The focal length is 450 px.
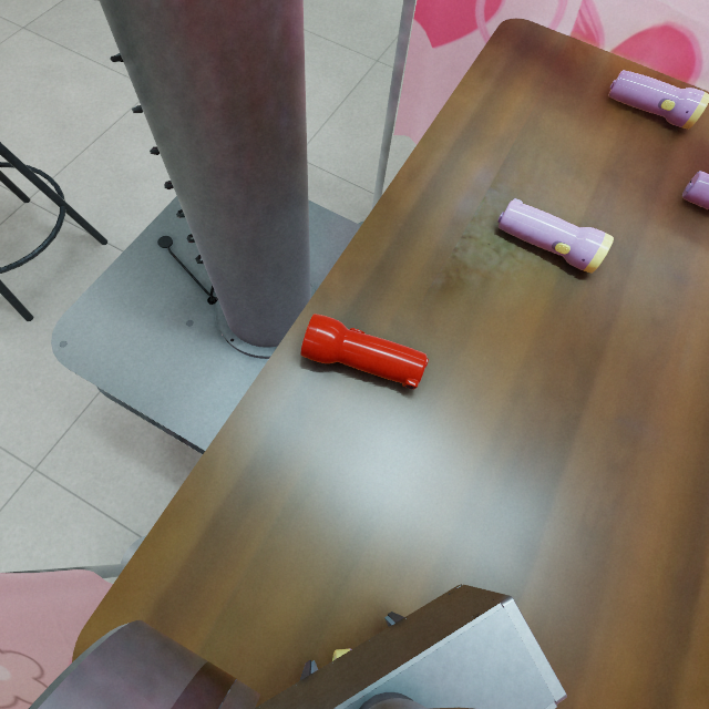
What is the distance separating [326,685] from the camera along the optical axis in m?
0.223

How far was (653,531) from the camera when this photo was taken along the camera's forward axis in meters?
0.415

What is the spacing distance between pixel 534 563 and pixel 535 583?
1.6cm

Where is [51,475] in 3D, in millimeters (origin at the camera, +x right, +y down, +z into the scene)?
(-730, 292, 1090)

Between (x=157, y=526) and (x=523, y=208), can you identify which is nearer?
(x=157, y=526)

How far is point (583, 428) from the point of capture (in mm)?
450

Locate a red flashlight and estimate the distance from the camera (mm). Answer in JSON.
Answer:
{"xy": [321, 329], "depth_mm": 422}

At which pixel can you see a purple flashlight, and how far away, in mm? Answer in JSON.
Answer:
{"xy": [522, 219], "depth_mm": 508}

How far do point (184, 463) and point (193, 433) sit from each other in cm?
43.2

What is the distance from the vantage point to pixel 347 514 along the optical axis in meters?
0.402

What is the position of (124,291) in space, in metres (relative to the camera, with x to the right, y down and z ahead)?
(-0.426, -0.116, 0.839)

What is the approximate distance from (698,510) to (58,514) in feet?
3.997

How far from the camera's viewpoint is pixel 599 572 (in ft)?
1.306

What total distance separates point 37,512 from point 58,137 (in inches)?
47.38

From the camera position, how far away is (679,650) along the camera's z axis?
37.8cm

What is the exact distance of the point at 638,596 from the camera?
1.288ft

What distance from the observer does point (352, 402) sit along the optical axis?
44.4cm

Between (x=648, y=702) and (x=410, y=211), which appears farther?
(x=410, y=211)

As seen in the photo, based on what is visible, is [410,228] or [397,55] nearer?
[410,228]
